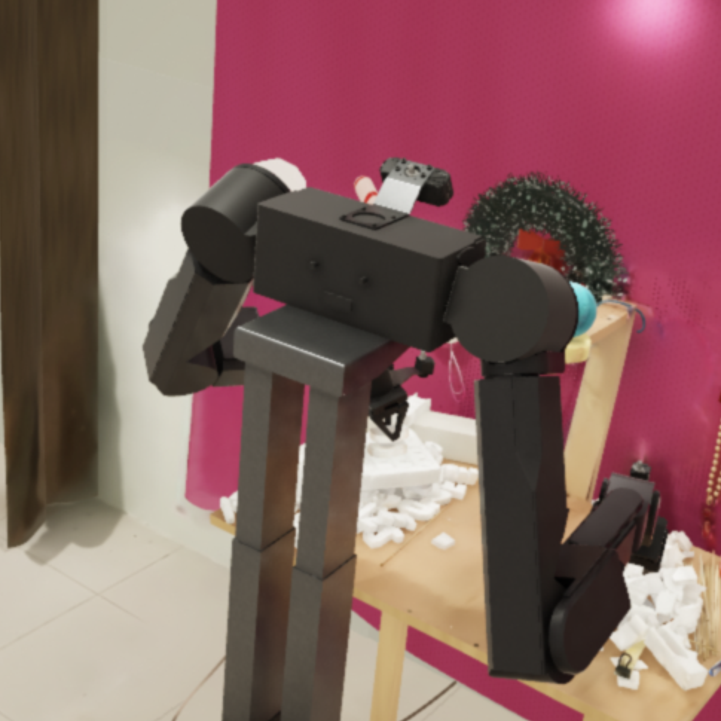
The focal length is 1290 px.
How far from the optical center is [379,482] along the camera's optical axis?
2.157 metres

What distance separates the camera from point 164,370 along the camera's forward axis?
1928mm

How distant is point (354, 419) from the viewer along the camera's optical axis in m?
1.524

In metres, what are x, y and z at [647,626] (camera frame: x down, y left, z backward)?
(0.383, -0.413, -1.885)

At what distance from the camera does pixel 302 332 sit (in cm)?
151.7

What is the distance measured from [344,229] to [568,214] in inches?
31.66

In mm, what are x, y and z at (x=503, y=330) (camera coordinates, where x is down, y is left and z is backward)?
(-33, -159, -1442)

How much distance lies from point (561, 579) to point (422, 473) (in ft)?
2.328

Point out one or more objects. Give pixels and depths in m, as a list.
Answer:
- green tinsel wreath (506,211): 2.270 m

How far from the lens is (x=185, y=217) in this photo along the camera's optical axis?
5.406ft

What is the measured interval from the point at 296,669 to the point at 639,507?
18.77 inches

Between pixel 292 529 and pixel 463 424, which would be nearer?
pixel 292 529

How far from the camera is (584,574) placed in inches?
57.83

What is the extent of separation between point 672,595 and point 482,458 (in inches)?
24.39

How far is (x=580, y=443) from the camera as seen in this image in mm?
2265

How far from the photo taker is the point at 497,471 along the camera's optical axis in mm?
1443

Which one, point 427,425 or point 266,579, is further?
point 427,425

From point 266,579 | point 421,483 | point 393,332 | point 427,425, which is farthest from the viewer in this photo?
point 427,425
